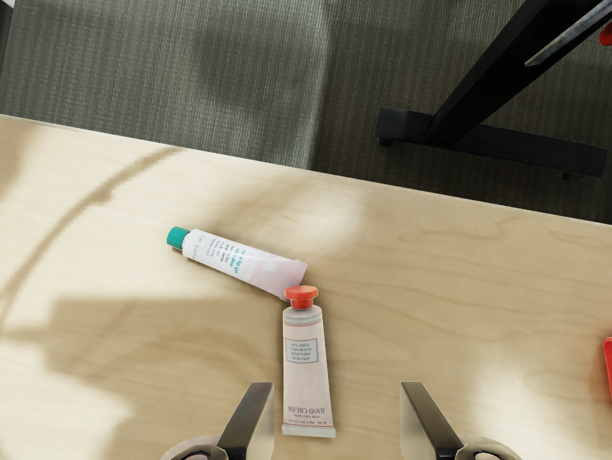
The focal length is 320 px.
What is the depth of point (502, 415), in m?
0.175
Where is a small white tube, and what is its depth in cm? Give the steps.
Pixel: (263, 274)
Edge pixels: (169, 231), (300, 284)
Span in pixels = sqrt((300 - 169)**2 + (284 - 231)**2) = 141 px
True span ~ 7.2 cm
Depth = focal length * true span / span in pixels = 320 * 7.2 / 141 = 16.3 cm
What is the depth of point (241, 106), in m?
0.943
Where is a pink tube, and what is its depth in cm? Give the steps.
Pixel: (310, 421)
Edge pixels: (283, 371), (327, 371)
Span in pixels = 327 - 283 = 44 px
True span ~ 2.3 cm
Depth = focal length * true span / span in pixels = 320 * 2.3 / 44 = 16.7 cm
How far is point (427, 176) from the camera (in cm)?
94.0
